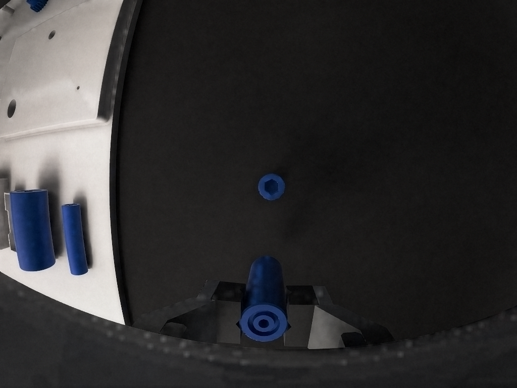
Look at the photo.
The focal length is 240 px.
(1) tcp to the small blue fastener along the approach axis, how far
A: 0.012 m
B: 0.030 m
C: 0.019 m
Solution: B
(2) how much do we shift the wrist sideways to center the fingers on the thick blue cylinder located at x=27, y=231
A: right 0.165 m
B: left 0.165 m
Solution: B
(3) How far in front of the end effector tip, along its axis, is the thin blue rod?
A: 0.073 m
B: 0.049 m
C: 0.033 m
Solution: C
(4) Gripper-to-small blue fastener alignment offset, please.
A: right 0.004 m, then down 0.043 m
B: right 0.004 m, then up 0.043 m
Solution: B
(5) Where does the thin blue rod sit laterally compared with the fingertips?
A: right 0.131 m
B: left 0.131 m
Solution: B
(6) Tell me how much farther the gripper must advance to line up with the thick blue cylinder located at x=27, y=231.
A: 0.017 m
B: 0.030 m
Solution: A
